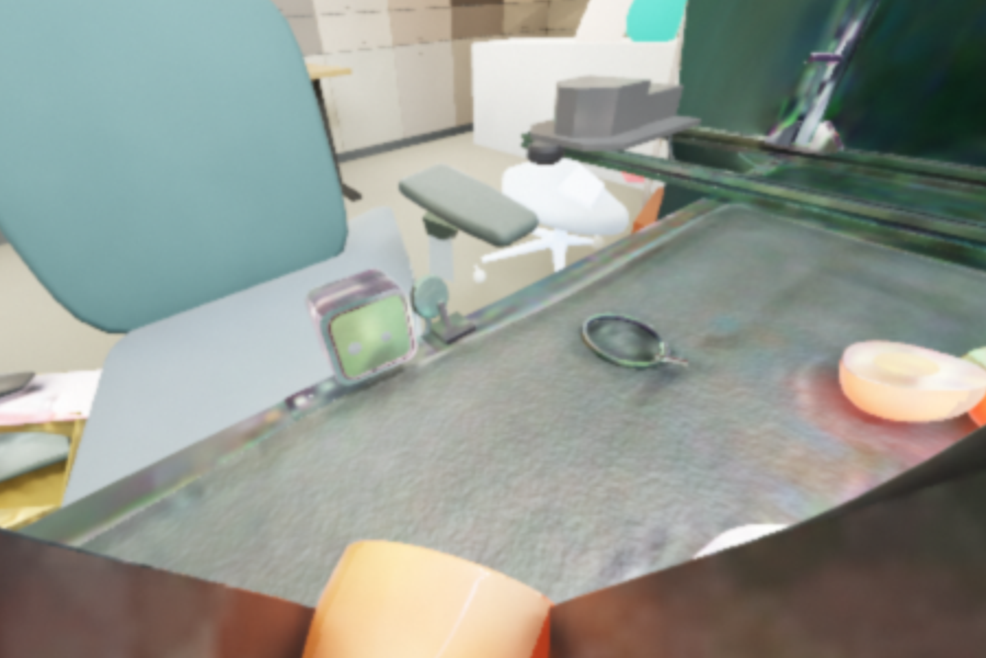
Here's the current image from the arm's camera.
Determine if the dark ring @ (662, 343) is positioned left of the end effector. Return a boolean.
False
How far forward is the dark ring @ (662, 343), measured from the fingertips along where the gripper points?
17.1 cm more.
